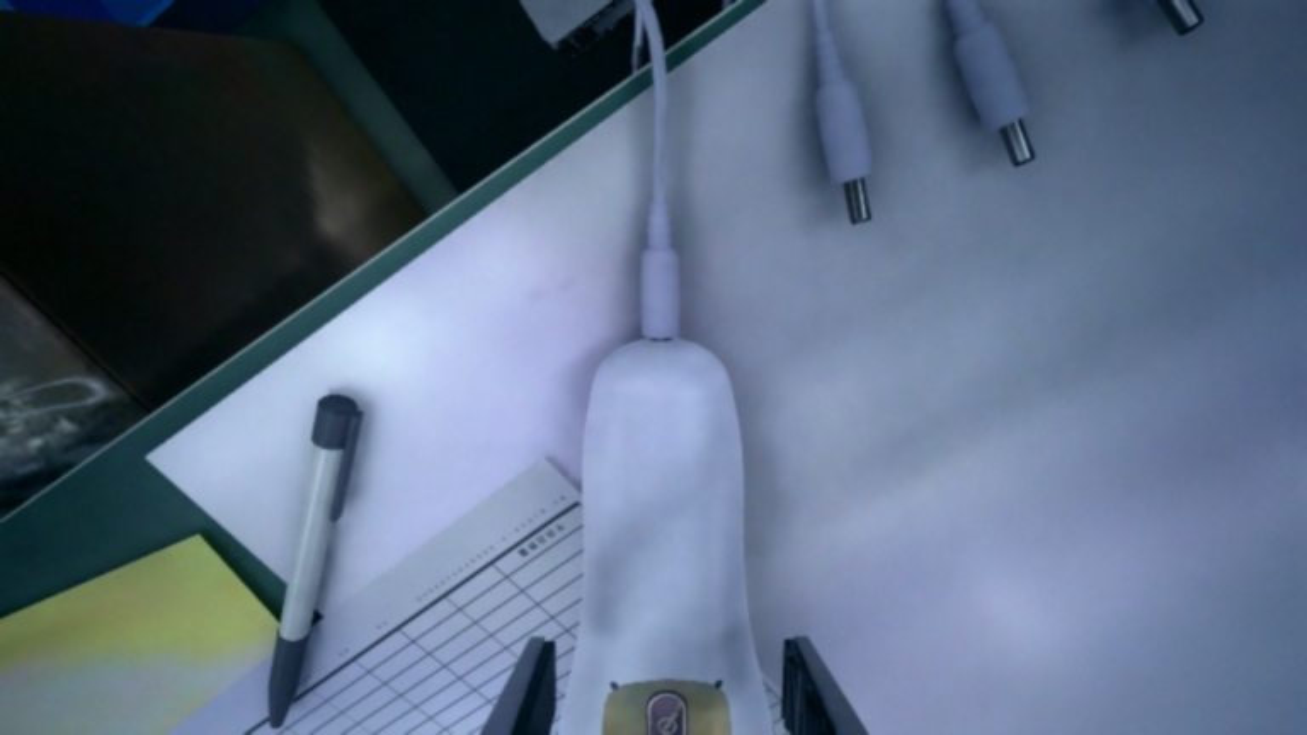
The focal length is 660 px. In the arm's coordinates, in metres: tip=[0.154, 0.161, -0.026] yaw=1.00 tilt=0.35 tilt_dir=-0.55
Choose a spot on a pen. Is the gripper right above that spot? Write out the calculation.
Pen: pixel (337, 434)
Where the gripper would land: (668, 652)
Error right in the picture ≈ -0.101 m
Error up in the picture ≈ 0.044 m
Picture right, in the arm's axes = (cos(yaw), sin(yaw)) = (cos(1.00), sin(1.00)) = (0.540, 0.841)
Picture up, in the arm's axes = (-sin(yaw), cos(yaw)) = (-0.841, 0.540)
Move = error right × picture right + error up × picture up = -0.101 × (0.540, 0.841) + 0.044 × (-0.841, 0.540) = (-0.092, -0.061) m
Goal = tip + move = (0.154, 0.161) + (-0.092, -0.061) = (0.062, 0.100) m
Distance to move = √((-0.092)² + (-0.061)²) = 0.110 m
Lined up (within 0.02 m)? 0.110 ≥ 0.02, so no
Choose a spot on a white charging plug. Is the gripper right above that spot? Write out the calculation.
White charging plug: pixel (661, 266)
Where the gripper would land: (668, 652)
Error right in the picture ≈ -0.002 m
Error up in the picture ≈ 0.098 m
Picture right, in the arm's axes = (cos(yaw), sin(yaw)) = (cos(1.00), sin(1.00)) = (0.540, 0.841)
Picture up, in the arm's axes = (-sin(yaw), cos(yaw)) = (-0.841, 0.540)
Move = error right × picture right + error up × picture up = -0.002 × (0.540, 0.841) + 0.098 × (-0.841, 0.540) = (-0.083, 0.051) m
Goal = tip + move = (0.154, 0.161) + (-0.083, 0.051) = (0.071, 0.212) m
Distance to move = √((-0.083)² + 0.051²) = 0.097 m
Lined up (within 0.02 m)? 0.097 ≥ 0.02, so no
